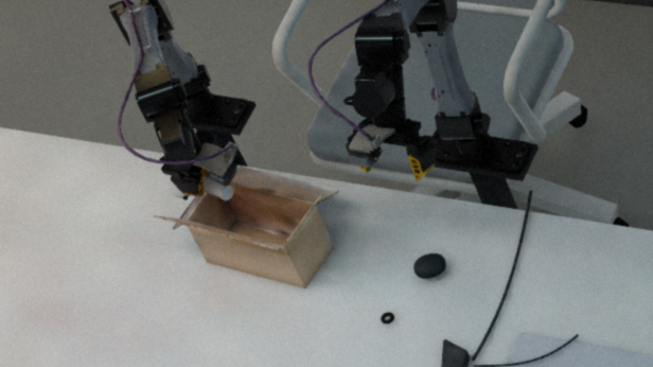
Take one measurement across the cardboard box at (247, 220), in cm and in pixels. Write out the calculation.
Physical span ≈ 28.3 cm
Endpoints: (187, 205), (331, 241)
Apparent span = √((331 − 187)² + (241 − 205)²) = 148 px
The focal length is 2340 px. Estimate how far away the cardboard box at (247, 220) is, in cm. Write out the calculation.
Depth = focal length × physical span / apparent span = 2340 × 28.3 / 148 = 447.4 cm
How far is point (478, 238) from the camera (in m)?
4.292
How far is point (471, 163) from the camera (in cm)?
439.4
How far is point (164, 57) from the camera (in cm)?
452.7
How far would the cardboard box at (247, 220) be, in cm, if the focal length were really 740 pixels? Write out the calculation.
Depth = focal length × physical span / apparent span = 740 × 28.3 / 148 = 141.5 cm
